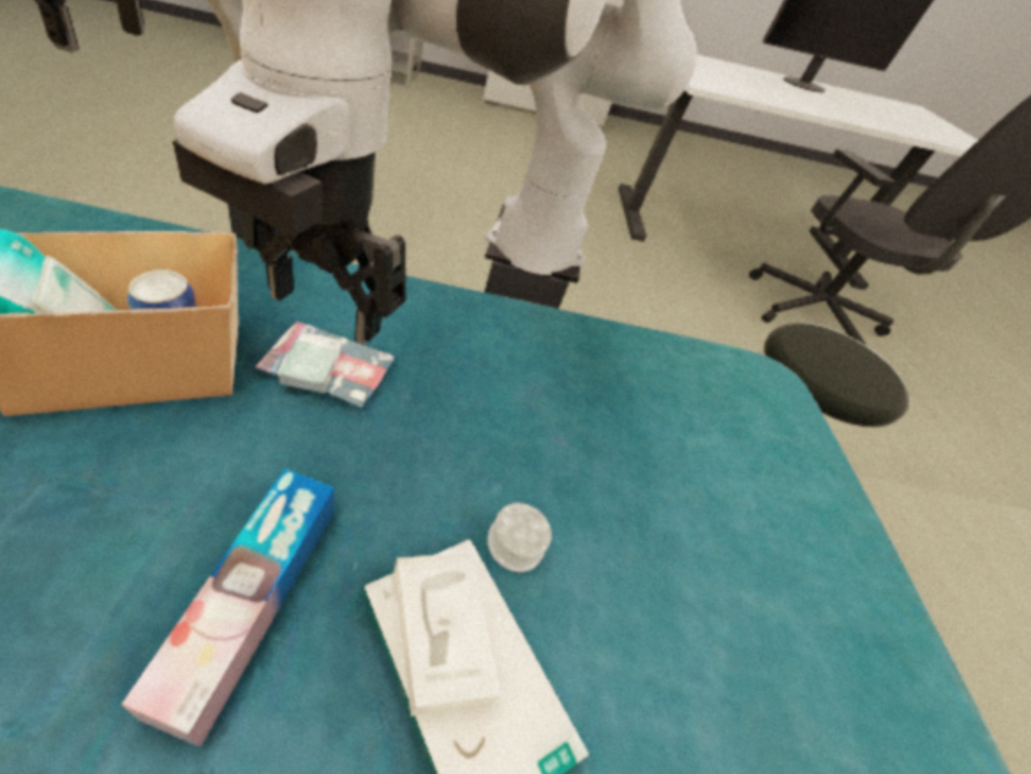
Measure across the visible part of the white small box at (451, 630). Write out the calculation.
True size: about 7.0 cm
Opposite edges: (401, 637), (487, 626)
Apparent size = sqrt((487 - 401)^2 + (637 - 626)^2) = 87 px
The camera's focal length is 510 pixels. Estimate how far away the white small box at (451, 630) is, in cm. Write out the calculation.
Depth = focal length * true size / apparent size = 510 * 7.0 / 87 = 41.0 cm
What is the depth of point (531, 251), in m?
0.883
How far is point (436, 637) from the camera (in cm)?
40.5
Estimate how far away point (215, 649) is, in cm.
38.1
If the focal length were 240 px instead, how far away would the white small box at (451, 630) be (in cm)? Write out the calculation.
Depth = focal length * true size / apparent size = 240 * 7.0 / 87 = 19.3 cm
